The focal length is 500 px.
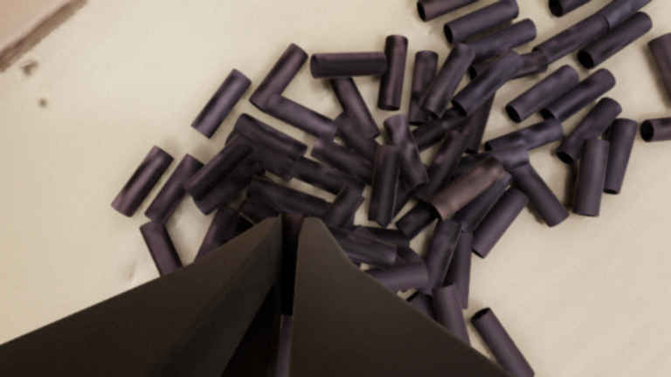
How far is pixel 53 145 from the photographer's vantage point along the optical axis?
144 mm

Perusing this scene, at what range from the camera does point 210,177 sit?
0.429ft

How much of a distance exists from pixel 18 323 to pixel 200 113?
3.05 inches

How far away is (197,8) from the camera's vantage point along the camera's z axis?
0.484ft

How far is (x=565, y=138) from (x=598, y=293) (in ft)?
0.145

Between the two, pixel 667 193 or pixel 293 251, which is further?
pixel 667 193

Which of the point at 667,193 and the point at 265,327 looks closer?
the point at 265,327

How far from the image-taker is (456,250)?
13.3cm

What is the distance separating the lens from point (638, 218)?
5.50 inches

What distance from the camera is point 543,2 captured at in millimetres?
146

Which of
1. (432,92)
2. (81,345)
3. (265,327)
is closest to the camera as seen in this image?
(81,345)

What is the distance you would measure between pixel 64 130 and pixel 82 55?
0.075ft

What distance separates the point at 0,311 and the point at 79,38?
0.081m

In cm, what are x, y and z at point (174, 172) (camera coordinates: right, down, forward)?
(-4.4, -0.4, 13.6)

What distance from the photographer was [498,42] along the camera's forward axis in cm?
13.8

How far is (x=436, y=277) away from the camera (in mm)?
128

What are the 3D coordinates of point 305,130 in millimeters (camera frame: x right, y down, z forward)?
(-8, -16, 138)
